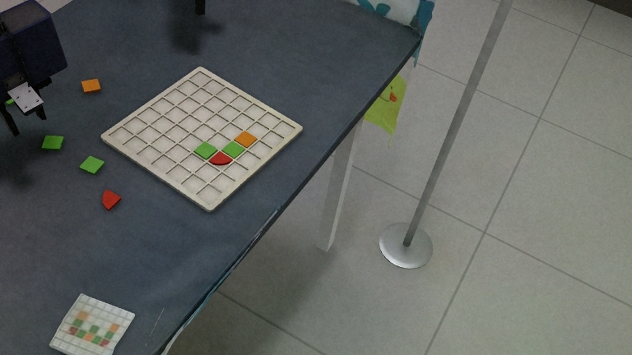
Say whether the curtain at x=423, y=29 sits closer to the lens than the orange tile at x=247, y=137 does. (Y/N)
N
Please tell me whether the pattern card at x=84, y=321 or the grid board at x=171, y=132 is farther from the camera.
The grid board
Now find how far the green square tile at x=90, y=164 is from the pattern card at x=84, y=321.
0.25 m
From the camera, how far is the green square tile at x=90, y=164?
0.92 m
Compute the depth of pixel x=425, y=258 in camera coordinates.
1.77 m
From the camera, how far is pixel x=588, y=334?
1.69 m
